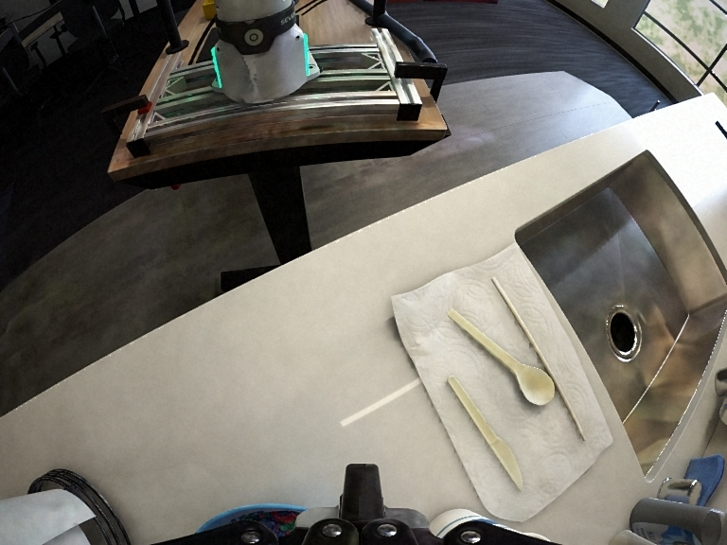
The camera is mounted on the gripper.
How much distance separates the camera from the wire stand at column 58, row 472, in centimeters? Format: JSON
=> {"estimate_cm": 19.8}
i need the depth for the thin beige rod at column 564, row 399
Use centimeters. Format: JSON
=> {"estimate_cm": 28.2}
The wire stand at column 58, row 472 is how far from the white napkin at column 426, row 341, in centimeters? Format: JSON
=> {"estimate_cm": 46.0}
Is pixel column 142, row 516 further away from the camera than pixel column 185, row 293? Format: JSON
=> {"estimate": false}
